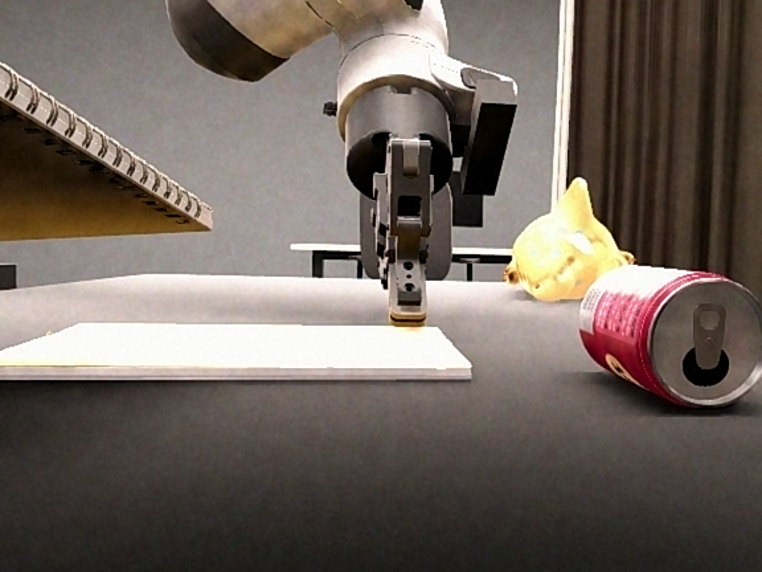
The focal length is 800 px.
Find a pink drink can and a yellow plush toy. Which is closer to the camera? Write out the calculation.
Pink drink can: pixel (647, 338), depth ≈ 29.5 cm
Yellow plush toy: pixel (552, 266), depth ≈ 82.4 cm
Compare the depths: 29.5 < 82.4
Closer to the camera: pink drink can
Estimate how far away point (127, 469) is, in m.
0.209
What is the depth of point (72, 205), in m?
0.280
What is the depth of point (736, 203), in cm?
116.4
